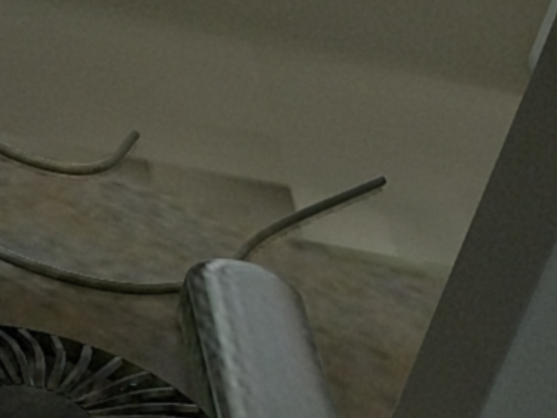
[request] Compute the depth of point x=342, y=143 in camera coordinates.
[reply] 1.51 meters
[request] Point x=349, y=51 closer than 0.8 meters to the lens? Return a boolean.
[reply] False
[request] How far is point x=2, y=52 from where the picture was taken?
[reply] 1.47 meters
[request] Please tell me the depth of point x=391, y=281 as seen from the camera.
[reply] 1.38 meters
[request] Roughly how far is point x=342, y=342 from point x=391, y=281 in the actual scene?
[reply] 0.09 meters
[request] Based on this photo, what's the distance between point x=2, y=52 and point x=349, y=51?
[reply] 0.29 meters
